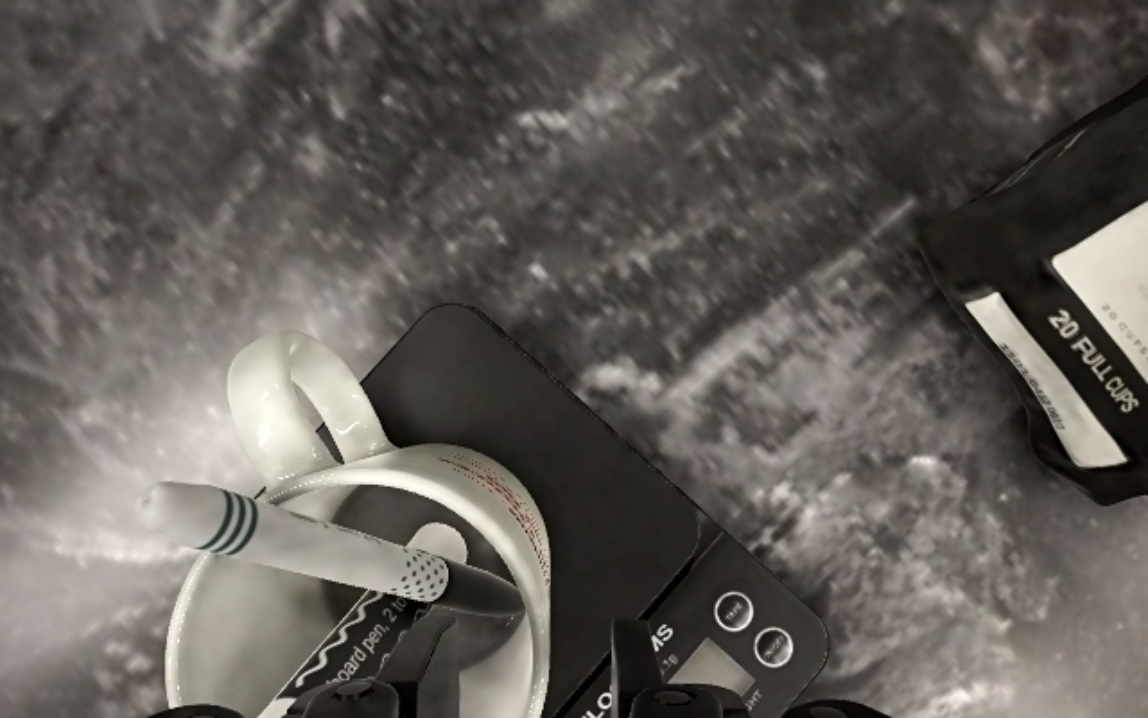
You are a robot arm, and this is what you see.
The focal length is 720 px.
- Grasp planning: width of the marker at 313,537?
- Approximately 1.2 centimetres.
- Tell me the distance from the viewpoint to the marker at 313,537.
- Around 15.3 centimetres.
